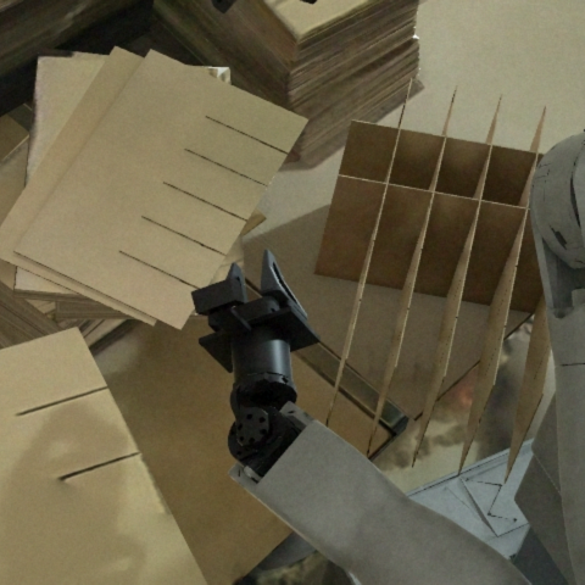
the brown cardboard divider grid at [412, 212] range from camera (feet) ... 8.6
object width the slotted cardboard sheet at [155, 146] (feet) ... 0.7
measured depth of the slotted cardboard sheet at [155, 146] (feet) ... 8.3
